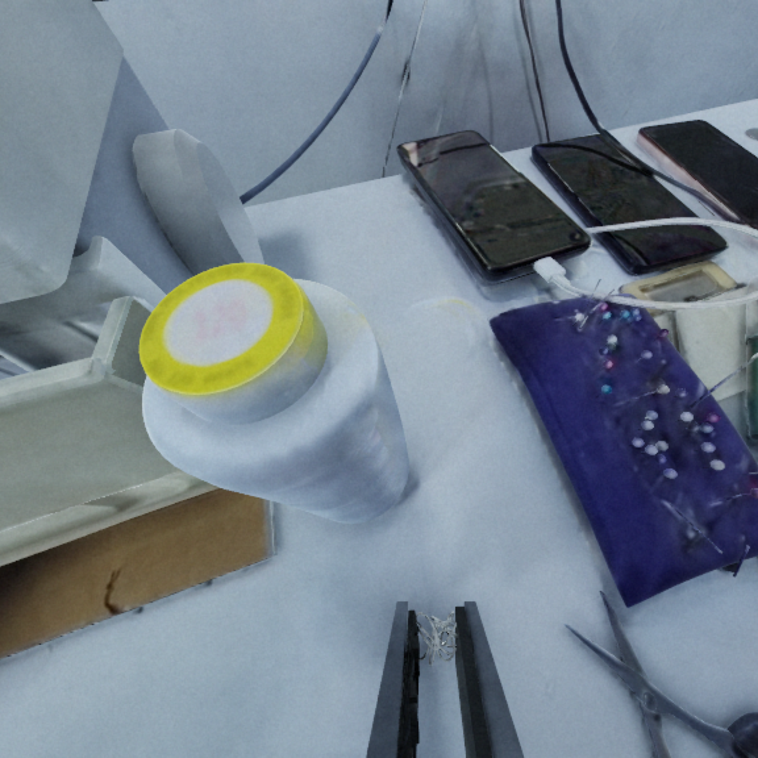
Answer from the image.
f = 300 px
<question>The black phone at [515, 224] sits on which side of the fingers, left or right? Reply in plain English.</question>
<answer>From the hand's current position, the black phone at [515, 224] is to the right.</answer>
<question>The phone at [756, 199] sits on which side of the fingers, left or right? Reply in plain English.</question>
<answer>From the hand's current position, the phone at [756, 199] is to the right.</answer>
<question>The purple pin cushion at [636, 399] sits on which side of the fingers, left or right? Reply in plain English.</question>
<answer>From the hand's current position, the purple pin cushion at [636, 399] is to the right.</answer>
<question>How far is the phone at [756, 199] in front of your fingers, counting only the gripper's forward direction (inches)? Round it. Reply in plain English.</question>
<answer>The remaining forward travel before the fingers are even with the phone at [756, 199] is 5in.</answer>
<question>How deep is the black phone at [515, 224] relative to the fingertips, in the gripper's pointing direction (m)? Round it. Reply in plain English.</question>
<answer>Along the gripper's pointing direction, the black phone at [515, 224] lies ahead of the fingertips by 0.10m.</answer>
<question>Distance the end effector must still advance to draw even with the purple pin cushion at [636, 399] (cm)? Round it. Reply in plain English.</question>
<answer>Along where the gripper points, the separation between its tips and the purple pin cushion at [636, 399] is 3cm.</answer>
